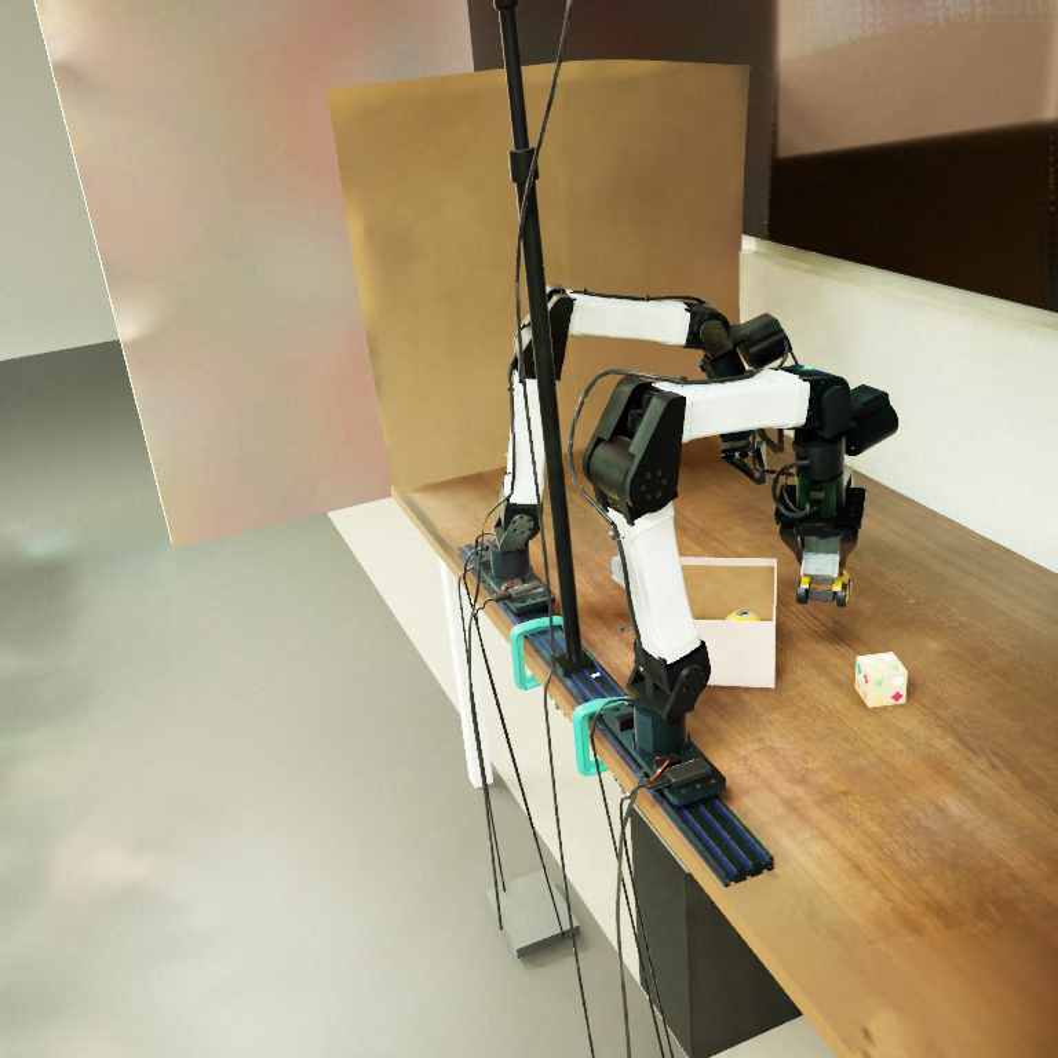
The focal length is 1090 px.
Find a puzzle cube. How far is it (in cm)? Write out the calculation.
Location: (876, 685)
Edges: (855, 683), (907, 676)
Apparent size = √((907 − 855)² + (683 − 676)²) = 52 px
Real size ≈ 7.0 cm
Depth = focal length × real size ÷ apparent size = 1090 × 7.0 ÷ 52 = 146.7 cm
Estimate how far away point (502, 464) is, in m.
2.296
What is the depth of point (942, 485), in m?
1.898
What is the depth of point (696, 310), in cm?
158.3
